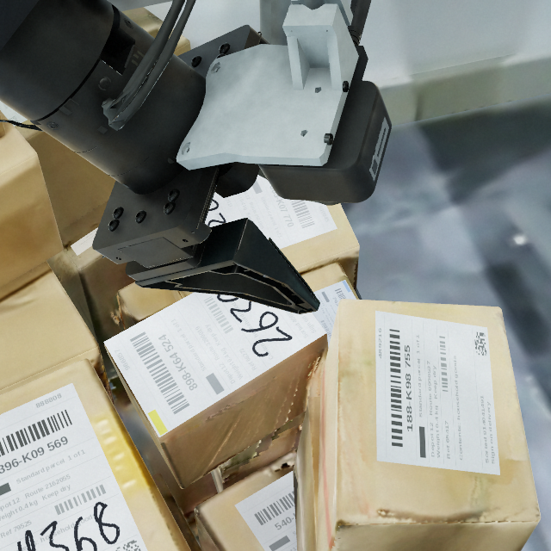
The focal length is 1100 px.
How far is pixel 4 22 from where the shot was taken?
369 mm

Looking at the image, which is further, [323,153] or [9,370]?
[9,370]

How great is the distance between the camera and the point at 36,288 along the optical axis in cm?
74.2

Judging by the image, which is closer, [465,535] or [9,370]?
[465,535]

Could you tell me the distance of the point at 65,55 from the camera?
0.408 meters

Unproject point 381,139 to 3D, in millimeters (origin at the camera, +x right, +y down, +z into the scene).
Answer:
(40, -51, 418)

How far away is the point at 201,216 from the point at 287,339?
0.276 m

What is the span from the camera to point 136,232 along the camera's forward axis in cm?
44.9

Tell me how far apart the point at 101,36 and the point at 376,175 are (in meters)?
0.117

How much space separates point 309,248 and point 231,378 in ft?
0.584

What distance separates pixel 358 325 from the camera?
2.087 feet

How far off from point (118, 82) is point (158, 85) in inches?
0.71

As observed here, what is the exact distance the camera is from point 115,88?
1.381ft

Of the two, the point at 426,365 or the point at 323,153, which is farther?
the point at 426,365

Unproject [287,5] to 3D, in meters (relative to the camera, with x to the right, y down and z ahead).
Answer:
(0.010, -0.223, 0.909)

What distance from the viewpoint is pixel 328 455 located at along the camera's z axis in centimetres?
62.8

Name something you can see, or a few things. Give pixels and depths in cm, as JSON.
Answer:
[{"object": "parcel", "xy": [461, 454], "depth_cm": 58.8}]

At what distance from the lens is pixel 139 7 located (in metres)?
0.883
